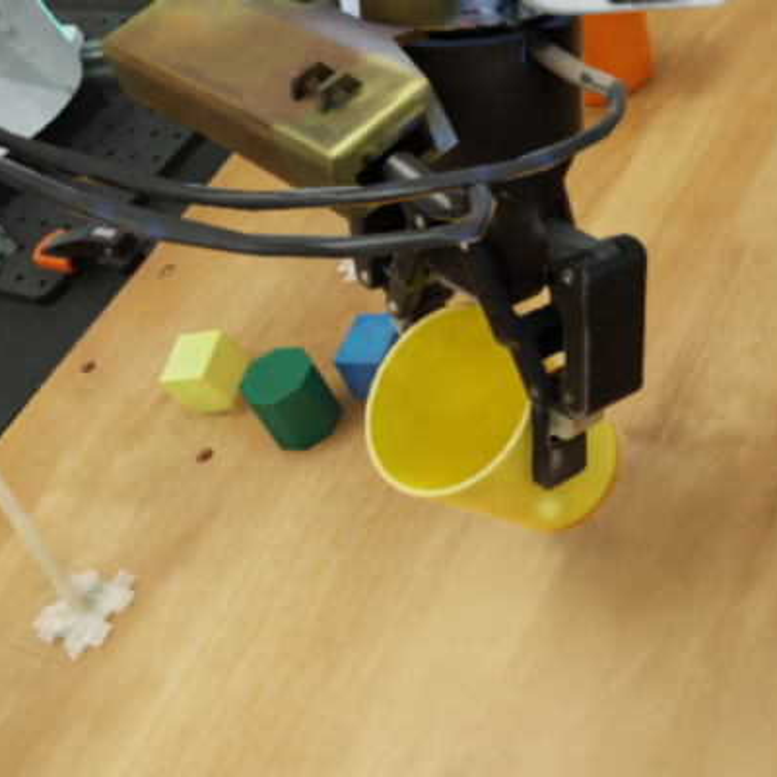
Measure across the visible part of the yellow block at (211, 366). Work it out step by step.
Real size ≈ 4.5 cm
Edge pixels: (192, 411), (225, 334)
Apparent size = sqrt((225 - 192)^2 + (411 - 334)^2) = 84 px
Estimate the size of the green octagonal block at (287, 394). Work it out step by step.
Real size ≈ 5.2 cm
Edge pixels: (262, 356), (320, 442)
Apparent size = sqrt((320 - 262)^2 + (442 - 356)^2) = 104 px
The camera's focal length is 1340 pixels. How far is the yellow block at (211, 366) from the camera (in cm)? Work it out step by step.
Distance from the camera = focal length * real size / apparent size = 1340 * 4.5 / 84 = 71.8 cm
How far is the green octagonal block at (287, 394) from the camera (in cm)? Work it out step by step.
Distance from the camera = focal length * real size / apparent size = 1340 * 5.2 / 104 = 67.0 cm
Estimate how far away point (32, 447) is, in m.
0.75
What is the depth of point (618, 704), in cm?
51.8
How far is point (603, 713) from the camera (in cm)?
51.8
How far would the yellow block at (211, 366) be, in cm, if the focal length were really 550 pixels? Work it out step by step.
Distance from the camera = focal length * real size / apparent size = 550 * 4.5 / 84 = 29.5 cm
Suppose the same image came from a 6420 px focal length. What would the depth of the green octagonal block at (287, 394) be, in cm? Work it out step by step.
Distance from the camera = focal length * real size / apparent size = 6420 * 5.2 / 104 = 321.0 cm
